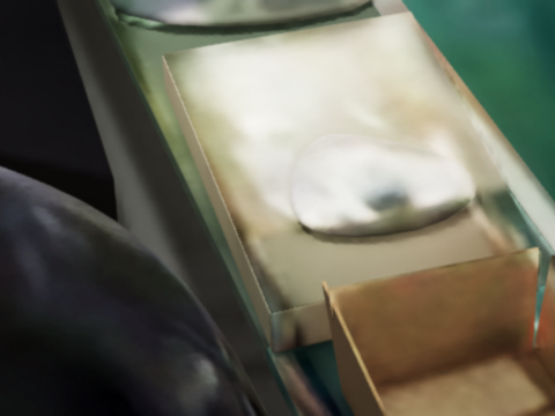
depth reading for the surface at [310, 307]:
6.8 ft.
depth reading for the surface at [158, 372]:
7.1 ft.
depth reading for the surface at [470, 316]:
6.5 ft.
